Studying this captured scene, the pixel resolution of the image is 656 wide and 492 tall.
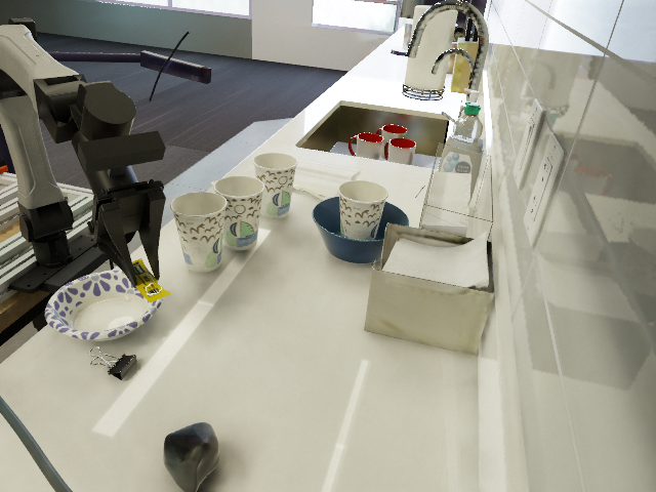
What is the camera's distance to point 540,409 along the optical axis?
1.345 feet

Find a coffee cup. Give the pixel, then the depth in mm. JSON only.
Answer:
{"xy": [202, 216], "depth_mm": 742}

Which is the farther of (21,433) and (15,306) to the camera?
(15,306)

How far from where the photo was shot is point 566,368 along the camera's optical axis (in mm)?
368

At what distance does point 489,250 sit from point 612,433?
48.4 cm

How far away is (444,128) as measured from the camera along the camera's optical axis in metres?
1.79

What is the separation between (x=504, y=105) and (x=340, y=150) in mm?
827

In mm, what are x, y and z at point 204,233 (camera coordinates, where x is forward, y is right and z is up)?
(764, -194, 20)

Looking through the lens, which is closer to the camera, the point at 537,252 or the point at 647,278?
the point at 647,278

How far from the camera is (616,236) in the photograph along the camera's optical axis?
1.058 ft

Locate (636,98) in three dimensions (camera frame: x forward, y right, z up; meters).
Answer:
(0.336, 0.213, 0.102)

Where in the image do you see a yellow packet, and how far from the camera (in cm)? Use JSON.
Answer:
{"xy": [158, 291], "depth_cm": 62.7}

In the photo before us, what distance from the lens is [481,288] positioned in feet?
2.08

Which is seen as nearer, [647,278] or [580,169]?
[647,278]

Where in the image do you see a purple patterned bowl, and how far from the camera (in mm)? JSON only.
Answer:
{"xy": [95, 305], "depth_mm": 718}

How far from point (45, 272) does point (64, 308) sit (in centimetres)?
32.9

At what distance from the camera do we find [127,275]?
640 millimetres

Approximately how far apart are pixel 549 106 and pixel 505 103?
513 millimetres

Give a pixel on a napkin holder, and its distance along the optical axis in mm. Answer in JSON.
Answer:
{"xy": [419, 306], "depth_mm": 665}

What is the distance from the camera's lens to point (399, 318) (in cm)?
68.4

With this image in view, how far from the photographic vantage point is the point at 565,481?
327 millimetres
